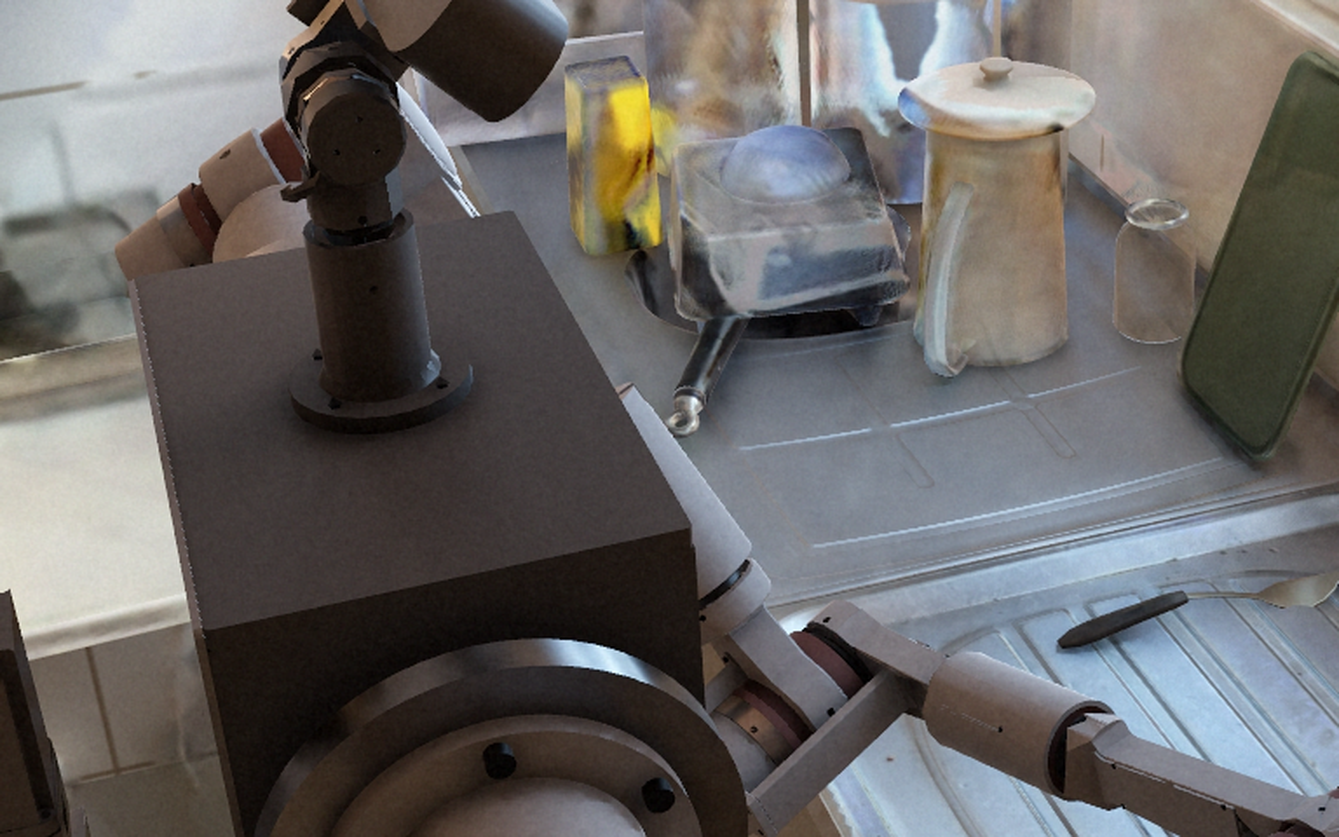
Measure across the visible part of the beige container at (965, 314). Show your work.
Physical size ≈ 12.1 cm
Edges: (918, 254), (1064, 256)
Apparent size = √((1064 - 918)² + (256 - 254)²) = 146 px
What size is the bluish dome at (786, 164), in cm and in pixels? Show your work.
Physical size ≈ 11.0 cm
Edges: (723, 164), (849, 164)
Apparent size = 849 - 723 = 126 px
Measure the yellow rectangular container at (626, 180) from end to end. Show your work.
Physical size ≈ 17.9 cm
Edges: (599, 59), (619, 252)
Apparent size = √((619 - 599)² + (252 - 59)²) = 194 px
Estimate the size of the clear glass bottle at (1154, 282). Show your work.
Physical size ≈ 12.1 cm
Edges: (1152, 343), (1157, 199)
Apparent size = √((1157 - 1152)² + (343 - 199)²) = 144 px
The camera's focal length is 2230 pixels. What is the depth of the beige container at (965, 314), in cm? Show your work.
Depth = focal length × physical size / apparent size = 2230 × 12.1 / 146 = 184.8 cm
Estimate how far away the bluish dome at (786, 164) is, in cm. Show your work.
Depth = focal length × physical size / apparent size = 2230 × 11.0 / 126 = 194.7 cm
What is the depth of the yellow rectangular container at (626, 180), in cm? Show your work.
Depth = focal length × physical size / apparent size = 2230 × 17.9 / 194 = 205.8 cm
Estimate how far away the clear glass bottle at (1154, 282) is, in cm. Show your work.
Depth = focal length × physical size / apparent size = 2230 × 12.1 / 144 = 187.4 cm
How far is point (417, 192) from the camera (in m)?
1.163
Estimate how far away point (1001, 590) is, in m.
1.573
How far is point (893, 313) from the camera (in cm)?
202.8
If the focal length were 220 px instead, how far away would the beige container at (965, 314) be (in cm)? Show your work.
Depth = focal length × physical size / apparent size = 220 × 12.1 / 146 = 18.2 cm
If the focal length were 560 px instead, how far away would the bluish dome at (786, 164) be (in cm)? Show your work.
Depth = focal length × physical size / apparent size = 560 × 11.0 / 126 = 48.9 cm
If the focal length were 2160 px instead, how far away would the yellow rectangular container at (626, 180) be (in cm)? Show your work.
Depth = focal length × physical size / apparent size = 2160 × 17.9 / 194 = 199.3 cm
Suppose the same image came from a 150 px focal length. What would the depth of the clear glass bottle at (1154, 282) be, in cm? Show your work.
Depth = focal length × physical size / apparent size = 150 × 12.1 / 144 = 12.6 cm
